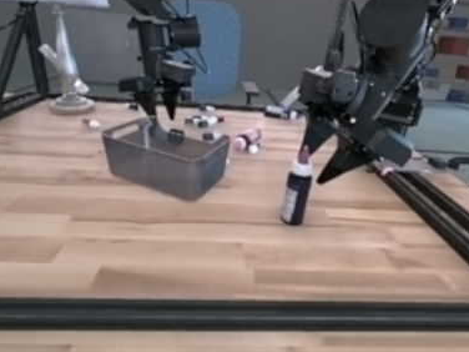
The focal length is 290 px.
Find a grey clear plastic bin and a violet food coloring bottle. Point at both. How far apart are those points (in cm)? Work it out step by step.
Grey clear plastic bin: at (152, 165), depth: about 44.6 cm
Violet food coloring bottle: at (297, 191), depth: about 39.5 cm
Difference across the image: about 21.6 cm
Depth difference = 44.6 - 39.5 = 5.1 cm
Total distance = sqrt(difference across the image^2 + depth difference^2) = sqrt(21.6^2 + 5.1^2) = 22.2 cm
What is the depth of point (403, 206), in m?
0.495
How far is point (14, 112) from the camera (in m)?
0.749
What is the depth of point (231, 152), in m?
0.641
